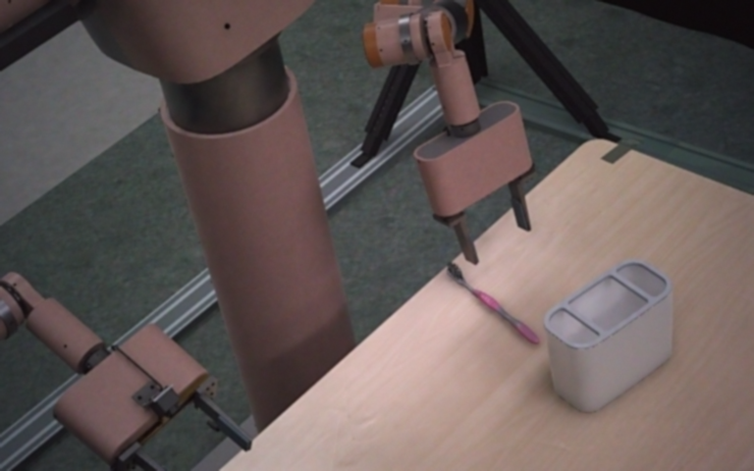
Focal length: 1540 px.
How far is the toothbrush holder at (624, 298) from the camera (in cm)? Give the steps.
True size ≈ 16.8 cm
Edges: (551, 375), (672, 291)
Apparent size = √((672 - 551)² + (375 - 291)²) = 147 px
Distance = focal length × true size / apparent size = 1540 × 16.8 / 147 = 176.0 cm
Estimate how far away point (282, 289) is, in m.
2.067
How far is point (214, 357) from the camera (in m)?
2.800
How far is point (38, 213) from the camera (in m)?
3.208
